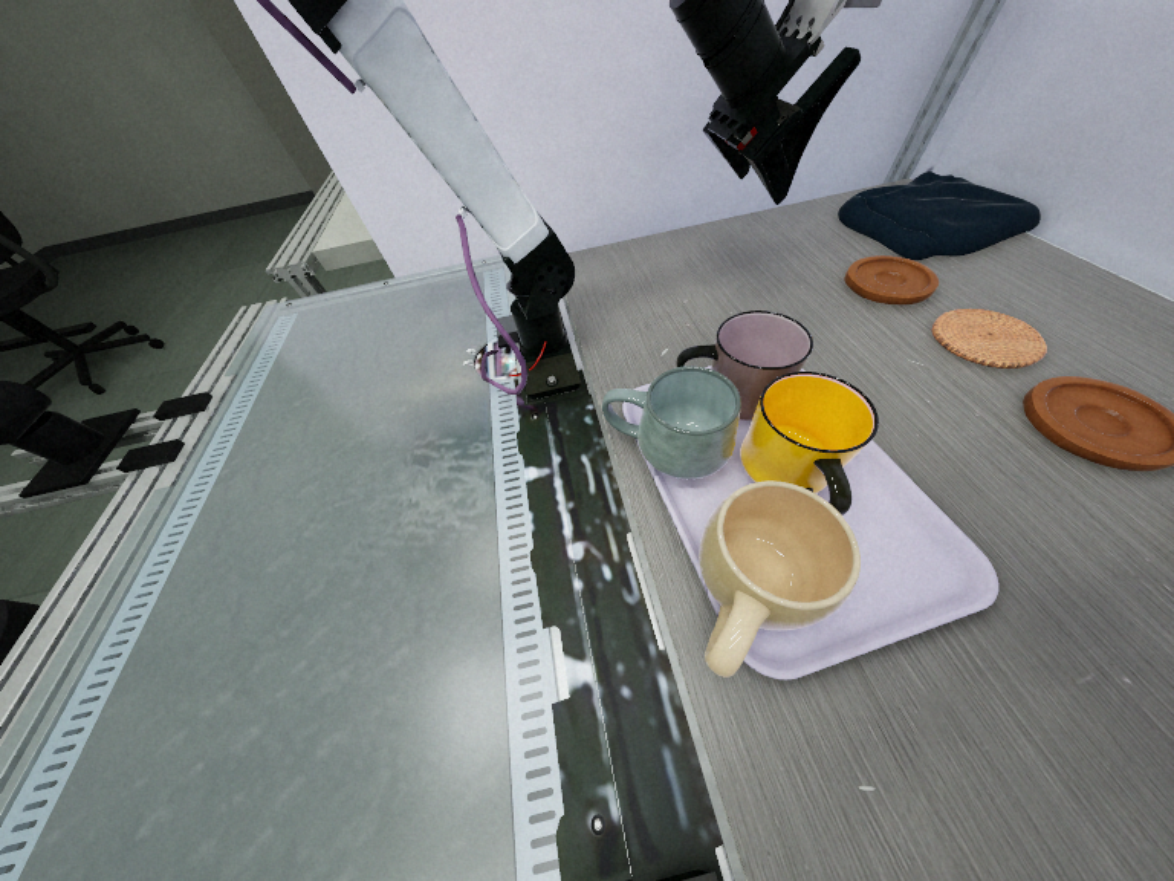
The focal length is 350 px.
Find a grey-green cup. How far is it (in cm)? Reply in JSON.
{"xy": [673, 433], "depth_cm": 29.5}
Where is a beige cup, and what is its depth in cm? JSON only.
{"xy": [791, 557], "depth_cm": 29.5}
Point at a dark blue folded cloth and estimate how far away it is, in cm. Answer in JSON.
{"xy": [948, 201], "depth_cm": 55.9}
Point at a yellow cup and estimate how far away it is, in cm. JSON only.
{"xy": [801, 406], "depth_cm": 34.1}
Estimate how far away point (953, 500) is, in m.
0.319
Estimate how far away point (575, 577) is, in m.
0.315
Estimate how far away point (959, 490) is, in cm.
32.4
